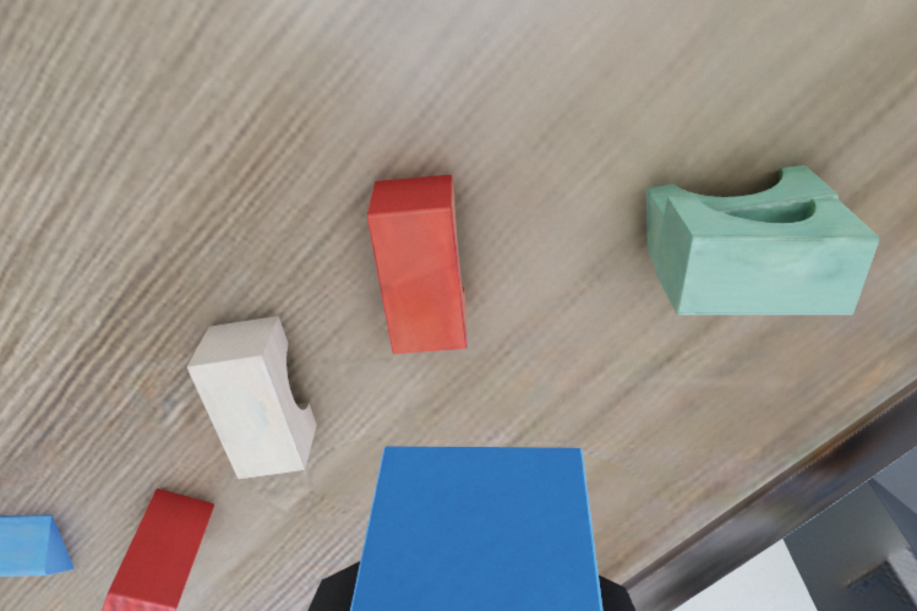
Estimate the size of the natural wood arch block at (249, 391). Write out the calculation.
Actual span ~ 6.8 cm
Endpoints: (226, 324), (278, 473)
Span in pixels = sqrt((278 - 226)**2 + (473 - 324)**2) = 158 px
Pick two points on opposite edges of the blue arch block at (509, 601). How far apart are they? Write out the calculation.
Actual span ~ 2.9 cm
Endpoints: (351, 601), (602, 601)
Span in pixels = 602 - 351 = 251 px
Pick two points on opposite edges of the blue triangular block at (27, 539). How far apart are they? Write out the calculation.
Actual span ~ 2.8 cm
Endpoints: (27, 515), (28, 575)
Span in pixels = sqrt((28 - 27)**2 + (575 - 515)**2) = 60 px
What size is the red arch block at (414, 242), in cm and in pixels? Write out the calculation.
Actual span ~ 6.6 cm
Endpoints: (407, 178), (426, 351)
Span in pixels = sqrt((426 - 407)**2 + (351 - 178)**2) = 174 px
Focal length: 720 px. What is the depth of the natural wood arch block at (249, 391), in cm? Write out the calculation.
Distance from the camera = focal length * actual span / span in pixels = 720 * 6.8 / 158 = 31.0 cm
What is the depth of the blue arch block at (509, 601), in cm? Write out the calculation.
Distance from the camera = focal length * actual span / span in pixels = 720 * 2.9 / 251 = 8.3 cm
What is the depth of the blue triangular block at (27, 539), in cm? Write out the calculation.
Distance from the camera = focal length * actual span / span in pixels = 720 * 2.8 / 60 = 33.6 cm
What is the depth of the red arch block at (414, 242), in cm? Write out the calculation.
Distance from the camera = focal length * actual span / span in pixels = 720 * 6.6 / 174 = 27.3 cm
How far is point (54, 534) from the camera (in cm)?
35.7
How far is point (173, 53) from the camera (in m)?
0.247
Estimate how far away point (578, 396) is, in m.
0.333
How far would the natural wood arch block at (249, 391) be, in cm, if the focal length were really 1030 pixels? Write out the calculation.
Distance from the camera = focal length * actual span / span in pixels = 1030 * 6.8 / 158 = 44.3 cm
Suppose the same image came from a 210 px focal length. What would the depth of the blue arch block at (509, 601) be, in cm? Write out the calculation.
Distance from the camera = focal length * actual span / span in pixels = 210 * 2.9 / 251 = 2.4 cm
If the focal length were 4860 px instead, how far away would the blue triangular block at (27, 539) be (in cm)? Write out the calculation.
Distance from the camera = focal length * actual span / span in pixels = 4860 * 2.8 / 60 = 226.8 cm
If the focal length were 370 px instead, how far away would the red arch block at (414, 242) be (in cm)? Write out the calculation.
Distance from the camera = focal length * actual span / span in pixels = 370 * 6.6 / 174 = 14.0 cm
